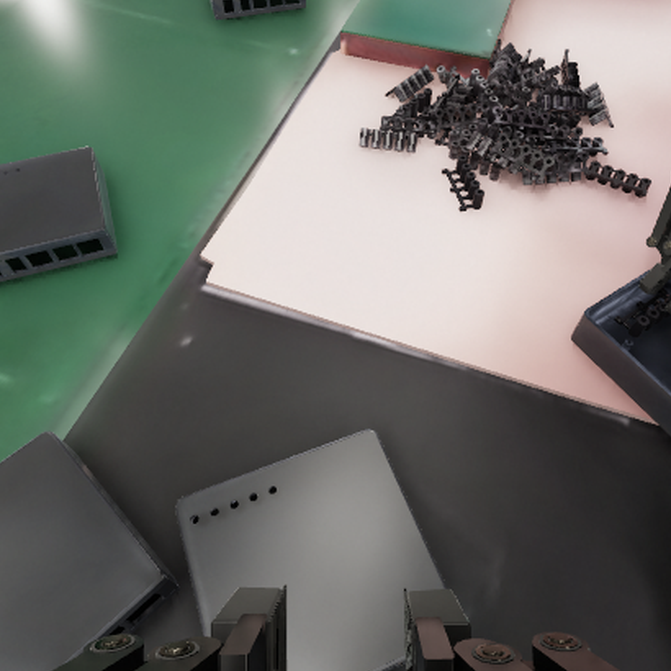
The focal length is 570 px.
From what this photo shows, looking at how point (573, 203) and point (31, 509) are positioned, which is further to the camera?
point (573, 203)

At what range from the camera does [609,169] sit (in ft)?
1.453

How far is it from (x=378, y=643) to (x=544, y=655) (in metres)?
0.204

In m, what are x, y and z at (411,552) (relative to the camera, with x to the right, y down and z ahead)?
(0.038, 0.106, 0.272)

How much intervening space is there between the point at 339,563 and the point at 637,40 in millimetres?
589

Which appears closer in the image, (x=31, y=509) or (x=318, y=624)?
(x=318, y=624)

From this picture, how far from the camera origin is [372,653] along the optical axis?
249mm

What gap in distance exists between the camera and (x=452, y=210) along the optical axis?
17.27 inches

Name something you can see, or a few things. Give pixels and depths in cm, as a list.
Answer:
- green slab (413, 22): 54.8 cm

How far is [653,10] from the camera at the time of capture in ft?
1.962

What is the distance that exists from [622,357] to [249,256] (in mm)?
259

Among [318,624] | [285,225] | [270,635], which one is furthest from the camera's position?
[285,225]

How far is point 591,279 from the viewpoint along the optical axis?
0.397 m

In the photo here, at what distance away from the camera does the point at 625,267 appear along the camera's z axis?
0.401 metres

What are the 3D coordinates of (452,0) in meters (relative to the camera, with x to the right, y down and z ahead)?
(0.119, -0.332, 0.569)

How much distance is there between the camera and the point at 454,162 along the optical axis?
470mm

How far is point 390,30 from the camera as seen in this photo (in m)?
0.541
